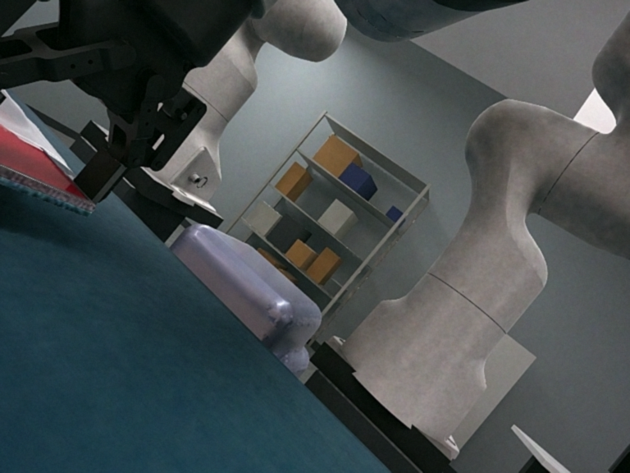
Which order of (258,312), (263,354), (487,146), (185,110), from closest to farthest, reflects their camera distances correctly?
1. (185,110)
2. (263,354)
3. (487,146)
4. (258,312)

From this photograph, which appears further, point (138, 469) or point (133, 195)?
point (133, 195)

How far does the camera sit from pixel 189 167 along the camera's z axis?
67.6cm

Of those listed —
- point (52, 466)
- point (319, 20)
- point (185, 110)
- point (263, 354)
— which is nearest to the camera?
point (52, 466)

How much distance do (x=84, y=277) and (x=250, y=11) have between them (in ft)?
0.62

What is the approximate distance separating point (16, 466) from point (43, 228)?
0.19 meters

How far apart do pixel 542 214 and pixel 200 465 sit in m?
0.47

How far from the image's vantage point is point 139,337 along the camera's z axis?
0.25 m

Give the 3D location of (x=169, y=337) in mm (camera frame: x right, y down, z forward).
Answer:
(-93, 64, 279)

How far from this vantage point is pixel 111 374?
201mm

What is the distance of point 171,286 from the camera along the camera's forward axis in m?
0.36

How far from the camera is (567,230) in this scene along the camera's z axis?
501mm

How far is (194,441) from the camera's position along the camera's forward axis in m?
0.20

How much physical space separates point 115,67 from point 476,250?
38.4cm

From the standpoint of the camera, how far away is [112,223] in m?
0.40

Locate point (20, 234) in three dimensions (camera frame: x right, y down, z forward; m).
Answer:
(-0.171, -0.001, 0.255)

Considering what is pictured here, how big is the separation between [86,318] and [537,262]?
1.391 feet

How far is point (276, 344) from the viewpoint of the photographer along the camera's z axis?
568 millimetres

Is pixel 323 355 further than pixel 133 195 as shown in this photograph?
No

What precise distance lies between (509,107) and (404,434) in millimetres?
383

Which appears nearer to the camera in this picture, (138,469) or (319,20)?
(138,469)

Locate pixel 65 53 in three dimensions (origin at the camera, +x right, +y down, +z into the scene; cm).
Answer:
(-12.2, -8.9, 21.4)

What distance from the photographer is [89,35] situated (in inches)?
8.72
